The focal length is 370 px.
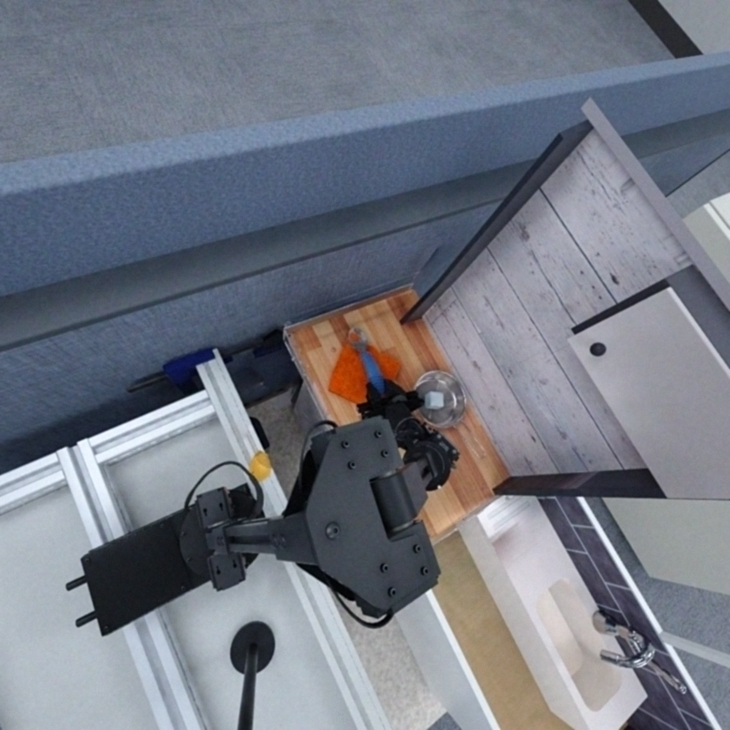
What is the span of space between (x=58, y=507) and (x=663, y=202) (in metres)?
0.782

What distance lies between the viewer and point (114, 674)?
0.480 m

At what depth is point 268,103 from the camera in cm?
148.0

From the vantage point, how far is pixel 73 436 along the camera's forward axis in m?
0.680

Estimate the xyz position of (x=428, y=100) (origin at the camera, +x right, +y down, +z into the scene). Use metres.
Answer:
(0.075, -0.314, 0.444)

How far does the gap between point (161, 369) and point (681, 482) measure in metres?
0.674

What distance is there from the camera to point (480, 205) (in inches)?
23.36

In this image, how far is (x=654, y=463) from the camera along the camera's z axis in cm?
36.0

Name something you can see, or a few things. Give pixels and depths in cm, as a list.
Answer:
- spoon (379, 385): 59.6 cm
- silver metal pan (456, 402): 67.2 cm

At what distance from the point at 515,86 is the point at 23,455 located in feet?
3.173

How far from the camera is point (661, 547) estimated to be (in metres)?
1.109

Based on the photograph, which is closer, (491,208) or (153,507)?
(153,507)

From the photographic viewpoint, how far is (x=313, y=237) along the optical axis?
49.2 cm

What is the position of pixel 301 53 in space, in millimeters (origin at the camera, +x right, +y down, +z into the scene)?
(-273, -1349, 1614)

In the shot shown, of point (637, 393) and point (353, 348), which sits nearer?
point (637, 393)

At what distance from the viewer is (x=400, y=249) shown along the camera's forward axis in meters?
0.607

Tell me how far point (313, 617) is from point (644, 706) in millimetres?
557

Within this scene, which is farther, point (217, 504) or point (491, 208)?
point (491, 208)
